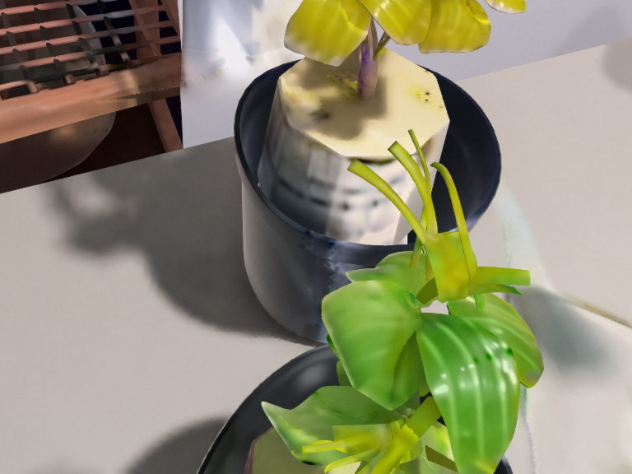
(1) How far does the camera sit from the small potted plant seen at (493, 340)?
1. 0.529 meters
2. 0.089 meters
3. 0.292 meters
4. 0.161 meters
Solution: 4.
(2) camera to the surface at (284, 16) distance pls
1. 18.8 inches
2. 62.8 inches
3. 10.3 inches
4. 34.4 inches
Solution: 1.
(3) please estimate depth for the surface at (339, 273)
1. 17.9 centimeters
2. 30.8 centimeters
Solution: 2.
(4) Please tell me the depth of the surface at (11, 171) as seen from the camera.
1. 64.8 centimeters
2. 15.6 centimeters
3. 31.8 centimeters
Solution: 1.
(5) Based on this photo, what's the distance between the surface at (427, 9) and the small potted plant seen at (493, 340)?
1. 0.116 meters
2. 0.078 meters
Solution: 1.
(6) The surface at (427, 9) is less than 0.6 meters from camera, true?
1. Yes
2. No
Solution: 1.
